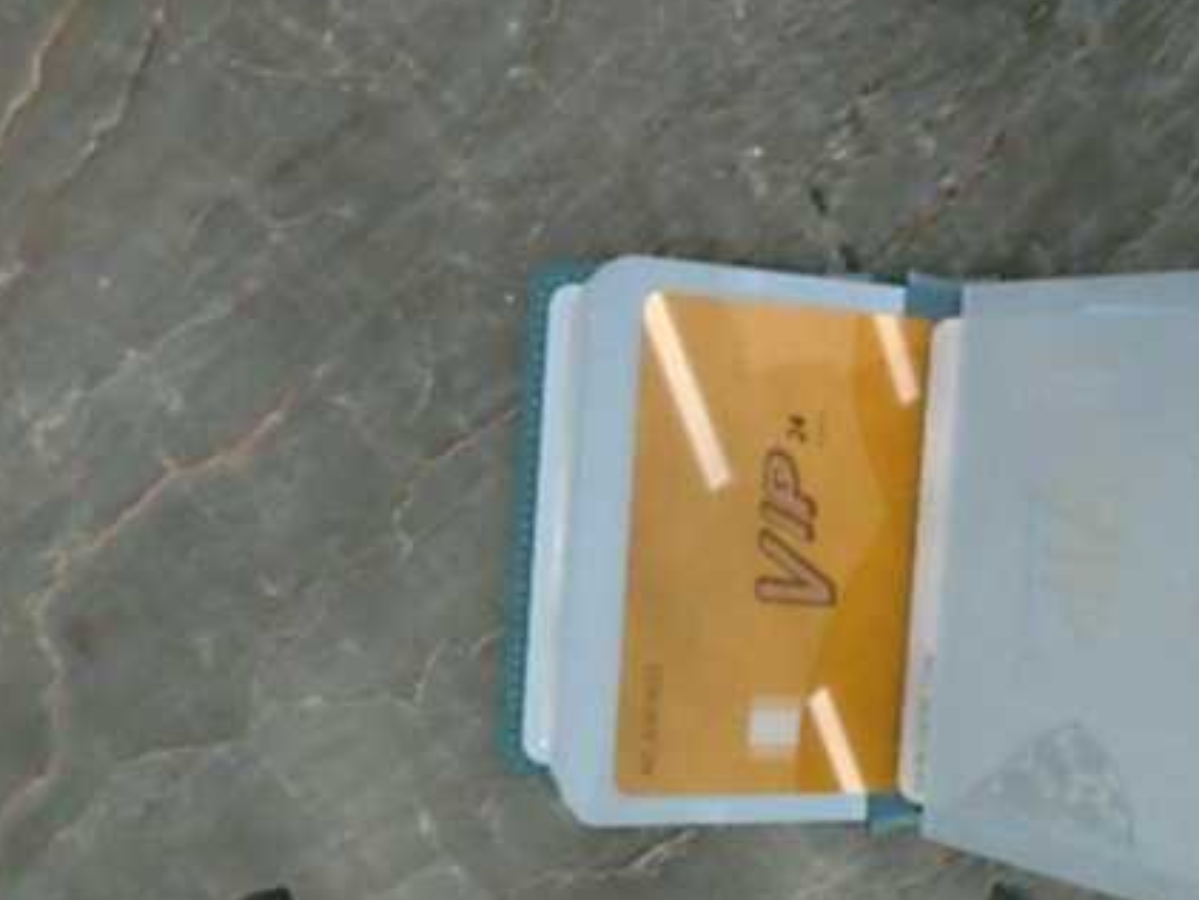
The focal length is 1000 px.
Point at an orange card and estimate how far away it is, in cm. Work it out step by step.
Location: (727, 462)
Endpoints: (757, 794), (788, 304)
Apparent size = √((788 − 757)² + (794 − 304)²) = 491 px
True size ≈ 8.5 cm
Distance from the camera = focal length × true size ÷ apparent size = 1000 × 8.5 ÷ 491 = 17.3 cm
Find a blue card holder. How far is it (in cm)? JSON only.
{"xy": [1120, 602], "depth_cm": 15.6}
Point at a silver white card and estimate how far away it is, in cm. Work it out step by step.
Location: (918, 716)
Endpoints: (910, 799), (947, 319)
Apparent size = √((947 − 910)² + (799 − 319)²) = 481 px
True size ≈ 8.5 cm
Distance from the camera = focal length × true size ÷ apparent size = 1000 × 8.5 ÷ 481 = 17.7 cm
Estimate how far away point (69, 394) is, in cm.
22.7
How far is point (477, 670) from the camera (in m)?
0.211
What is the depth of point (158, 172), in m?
0.222
